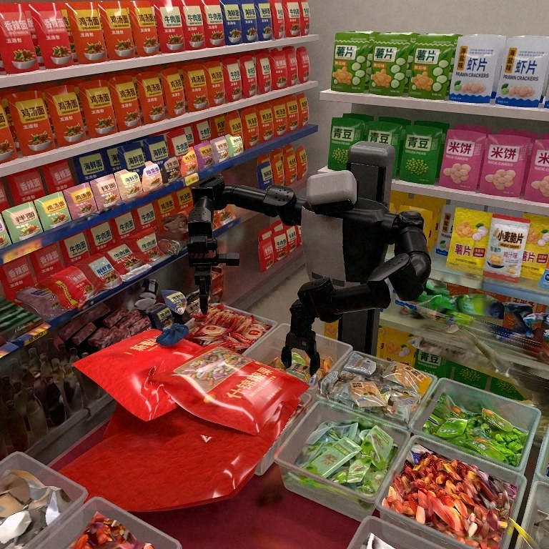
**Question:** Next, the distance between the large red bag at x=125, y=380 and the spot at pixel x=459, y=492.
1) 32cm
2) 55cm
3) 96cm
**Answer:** 3

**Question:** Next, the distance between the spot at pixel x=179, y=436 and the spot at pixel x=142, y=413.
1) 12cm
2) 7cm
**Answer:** 1

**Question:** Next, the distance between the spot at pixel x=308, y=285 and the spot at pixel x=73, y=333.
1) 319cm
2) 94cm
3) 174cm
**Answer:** 3

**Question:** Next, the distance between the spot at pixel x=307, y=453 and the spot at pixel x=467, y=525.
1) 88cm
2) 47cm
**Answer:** 2

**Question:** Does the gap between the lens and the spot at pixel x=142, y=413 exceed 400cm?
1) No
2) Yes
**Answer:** 1

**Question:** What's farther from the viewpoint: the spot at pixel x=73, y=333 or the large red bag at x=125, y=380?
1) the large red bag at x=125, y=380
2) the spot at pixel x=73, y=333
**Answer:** 2

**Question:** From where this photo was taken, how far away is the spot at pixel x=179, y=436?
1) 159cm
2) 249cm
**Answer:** 1

